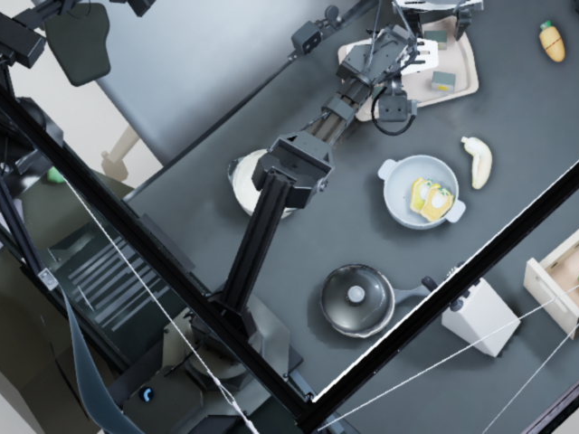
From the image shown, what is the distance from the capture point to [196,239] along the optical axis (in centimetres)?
433.0

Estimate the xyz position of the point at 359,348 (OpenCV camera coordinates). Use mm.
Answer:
(115, 215, 4257)

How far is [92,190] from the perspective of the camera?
9.856 feet

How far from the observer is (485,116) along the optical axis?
14.334ft

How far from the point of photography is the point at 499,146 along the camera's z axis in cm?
435.1

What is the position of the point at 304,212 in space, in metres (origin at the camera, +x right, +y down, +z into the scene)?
(0.025, -0.007, 4.334)

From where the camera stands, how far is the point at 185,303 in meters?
2.964

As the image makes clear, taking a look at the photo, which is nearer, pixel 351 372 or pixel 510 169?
pixel 351 372

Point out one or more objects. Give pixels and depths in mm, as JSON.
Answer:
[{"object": "banana", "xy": [484, 166], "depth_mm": 4308}, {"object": "yellow vegetable", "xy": [431, 208], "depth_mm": 4293}, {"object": "glass lid", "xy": [361, 287], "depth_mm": 4239}]

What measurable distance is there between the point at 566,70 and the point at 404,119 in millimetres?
326

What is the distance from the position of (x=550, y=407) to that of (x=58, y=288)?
83.0cm

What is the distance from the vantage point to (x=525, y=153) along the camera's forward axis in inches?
171.06

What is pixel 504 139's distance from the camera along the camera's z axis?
4354mm

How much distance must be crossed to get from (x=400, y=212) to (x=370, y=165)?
0.101m

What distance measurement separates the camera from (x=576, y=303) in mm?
4249

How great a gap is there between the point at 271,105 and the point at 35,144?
1.405 metres

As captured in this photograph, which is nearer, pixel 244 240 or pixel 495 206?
pixel 244 240

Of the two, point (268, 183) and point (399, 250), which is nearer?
point (268, 183)
